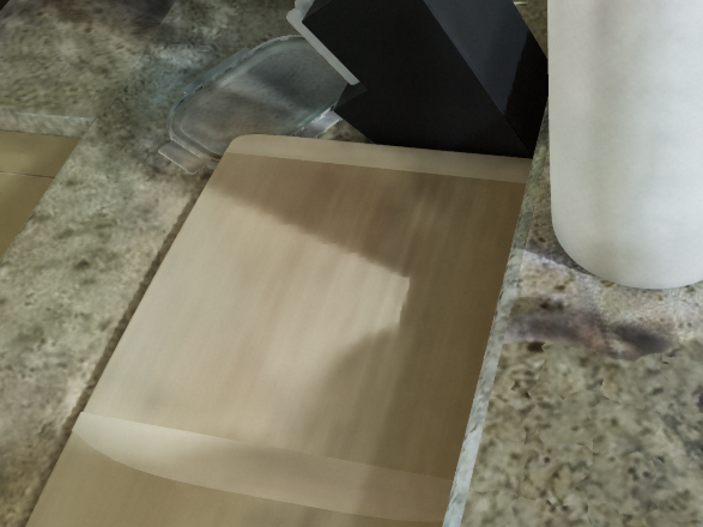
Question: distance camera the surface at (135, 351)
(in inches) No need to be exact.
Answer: 35

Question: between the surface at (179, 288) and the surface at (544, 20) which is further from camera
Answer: surface at (544, 20)

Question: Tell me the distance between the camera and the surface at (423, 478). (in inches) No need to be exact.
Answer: 30

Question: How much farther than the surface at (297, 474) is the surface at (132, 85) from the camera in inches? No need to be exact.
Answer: 14

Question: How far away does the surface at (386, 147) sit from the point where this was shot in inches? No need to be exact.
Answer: 39

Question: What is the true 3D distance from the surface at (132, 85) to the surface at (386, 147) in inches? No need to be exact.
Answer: 12

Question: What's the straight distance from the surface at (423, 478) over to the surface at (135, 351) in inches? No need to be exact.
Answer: 10

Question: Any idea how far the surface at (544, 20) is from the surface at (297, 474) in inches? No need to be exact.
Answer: 23

